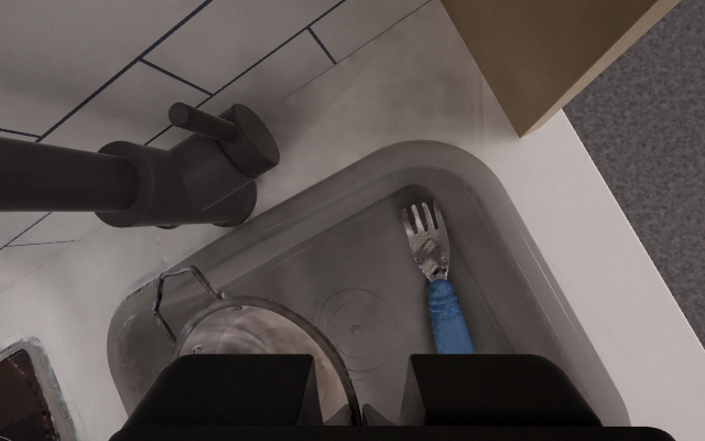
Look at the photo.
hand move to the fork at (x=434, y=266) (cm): 5.0 to the right, then 2.0 up, then 8.9 forward
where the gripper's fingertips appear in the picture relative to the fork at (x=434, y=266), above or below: below
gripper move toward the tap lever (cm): 4.3 to the left, then 10.9 up, then 2.6 forward
